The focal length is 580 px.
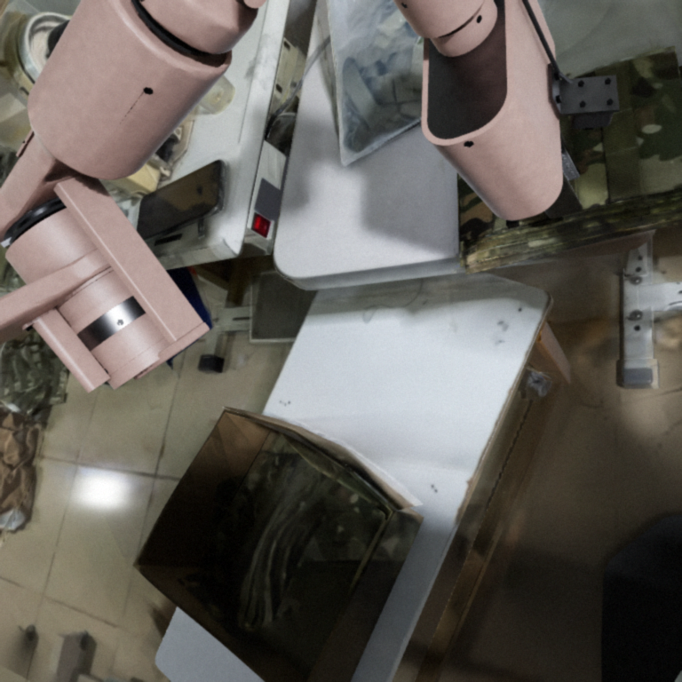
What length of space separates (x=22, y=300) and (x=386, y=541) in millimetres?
495

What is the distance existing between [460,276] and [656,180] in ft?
1.258

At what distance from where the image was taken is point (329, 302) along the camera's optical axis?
96.6 cm

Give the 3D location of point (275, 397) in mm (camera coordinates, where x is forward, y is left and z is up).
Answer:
(969, 109, -94)

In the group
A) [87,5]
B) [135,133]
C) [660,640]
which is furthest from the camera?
[660,640]

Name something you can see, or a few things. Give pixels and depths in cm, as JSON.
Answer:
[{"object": "black smartphone", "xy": [165, 219], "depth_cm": 77.1}]

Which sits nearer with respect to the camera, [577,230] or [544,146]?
[544,146]

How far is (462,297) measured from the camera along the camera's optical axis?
2.720 ft

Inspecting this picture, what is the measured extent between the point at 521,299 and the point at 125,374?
0.563 metres

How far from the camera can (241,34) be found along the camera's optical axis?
26.0cm

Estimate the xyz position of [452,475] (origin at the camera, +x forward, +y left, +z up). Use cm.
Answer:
(75.9, -14.6, -17.6)

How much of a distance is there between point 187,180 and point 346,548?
511 millimetres

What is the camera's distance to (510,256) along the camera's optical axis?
538 millimetres

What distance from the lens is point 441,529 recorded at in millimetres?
746

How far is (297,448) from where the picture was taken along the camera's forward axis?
90.9 centimetres

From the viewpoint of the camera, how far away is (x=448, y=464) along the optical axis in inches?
30.20

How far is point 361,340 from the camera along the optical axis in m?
0.905

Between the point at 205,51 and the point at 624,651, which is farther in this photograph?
the point at 624,651
